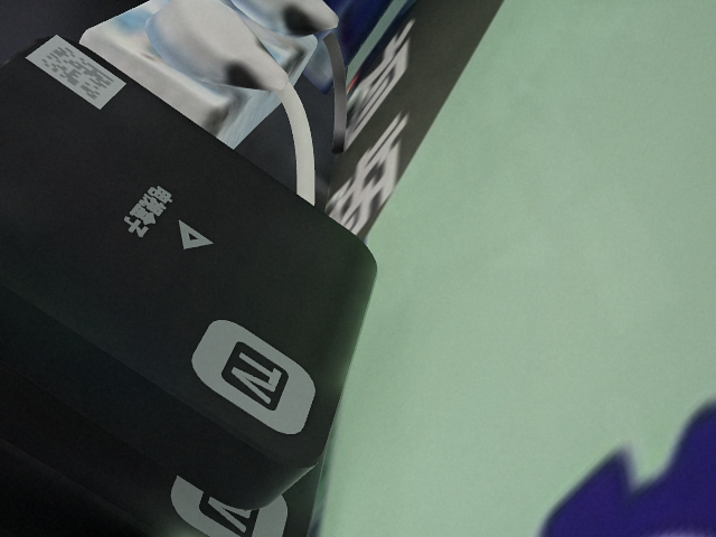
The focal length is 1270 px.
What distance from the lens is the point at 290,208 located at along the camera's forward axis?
339 mm

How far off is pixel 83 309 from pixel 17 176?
3.9 cm

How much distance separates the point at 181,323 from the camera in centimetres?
27.1

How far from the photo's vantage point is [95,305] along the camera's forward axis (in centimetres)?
25.7

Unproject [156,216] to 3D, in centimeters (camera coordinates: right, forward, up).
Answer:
(-4.7, 29.6, 1.2)

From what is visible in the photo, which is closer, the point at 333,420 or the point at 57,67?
the point at 333,420

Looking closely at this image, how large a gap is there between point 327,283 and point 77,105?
0.249ft

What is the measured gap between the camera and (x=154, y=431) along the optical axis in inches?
10.18

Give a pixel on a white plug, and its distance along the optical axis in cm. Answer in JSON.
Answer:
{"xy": [201, 56], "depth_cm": 43.5}

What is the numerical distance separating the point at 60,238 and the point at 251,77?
0.18 meters

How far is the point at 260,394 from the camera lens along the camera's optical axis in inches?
10.58

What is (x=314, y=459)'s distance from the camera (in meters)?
0.26

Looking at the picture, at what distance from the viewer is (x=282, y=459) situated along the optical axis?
0.846 ft

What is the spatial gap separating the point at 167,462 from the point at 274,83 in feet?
0.68

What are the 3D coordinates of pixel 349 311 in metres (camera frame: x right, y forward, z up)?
(-0.002, 0.318, -0.011)

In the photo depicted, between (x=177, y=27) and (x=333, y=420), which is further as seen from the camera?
(x=177, y=27)

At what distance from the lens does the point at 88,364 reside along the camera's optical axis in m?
0.25

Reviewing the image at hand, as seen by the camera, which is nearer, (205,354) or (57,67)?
(205,354)

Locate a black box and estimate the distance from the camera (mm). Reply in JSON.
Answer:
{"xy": [195, 378], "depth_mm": 259}
